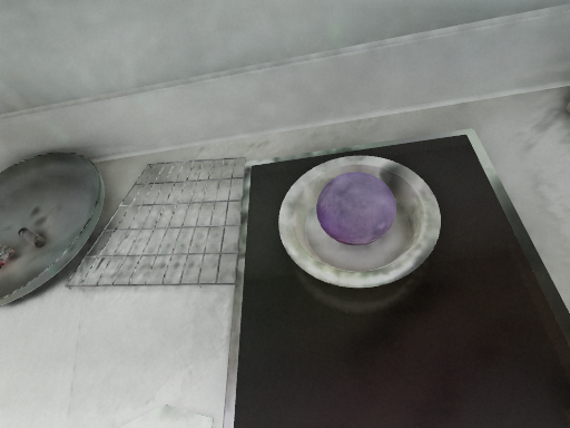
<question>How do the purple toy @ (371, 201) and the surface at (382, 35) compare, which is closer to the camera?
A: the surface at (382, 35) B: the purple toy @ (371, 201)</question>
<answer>B</answer>
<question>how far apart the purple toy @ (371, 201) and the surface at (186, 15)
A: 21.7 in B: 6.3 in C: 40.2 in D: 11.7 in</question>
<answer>D</answer>
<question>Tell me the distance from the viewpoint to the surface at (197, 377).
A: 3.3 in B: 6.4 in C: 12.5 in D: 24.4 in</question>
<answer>C</answer>
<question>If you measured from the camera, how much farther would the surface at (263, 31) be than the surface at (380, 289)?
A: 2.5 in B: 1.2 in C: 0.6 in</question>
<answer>A</answer>
